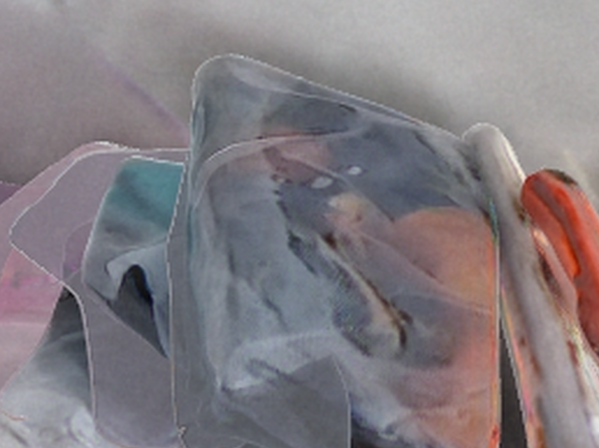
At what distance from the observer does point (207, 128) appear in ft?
0.745

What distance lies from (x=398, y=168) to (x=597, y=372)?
0.341 ft

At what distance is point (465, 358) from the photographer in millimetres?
185

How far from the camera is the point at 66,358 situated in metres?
0.196

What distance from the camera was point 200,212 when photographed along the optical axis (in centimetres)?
19.7

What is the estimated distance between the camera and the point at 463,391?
0.577 ft

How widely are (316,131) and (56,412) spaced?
0.422 feet

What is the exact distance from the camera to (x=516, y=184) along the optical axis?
0.269 m

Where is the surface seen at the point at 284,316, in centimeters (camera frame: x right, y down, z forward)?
(-0.3, 2.3, 16.5)

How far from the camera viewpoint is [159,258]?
203mm

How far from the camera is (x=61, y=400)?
184 mm

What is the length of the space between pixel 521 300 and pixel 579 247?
0.097ft

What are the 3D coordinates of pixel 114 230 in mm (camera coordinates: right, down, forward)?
(-63, 1, 217)

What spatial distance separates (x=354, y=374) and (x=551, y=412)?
0.274 ft

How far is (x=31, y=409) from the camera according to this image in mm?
182

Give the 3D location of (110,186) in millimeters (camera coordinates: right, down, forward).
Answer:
(-75, -16, 250)
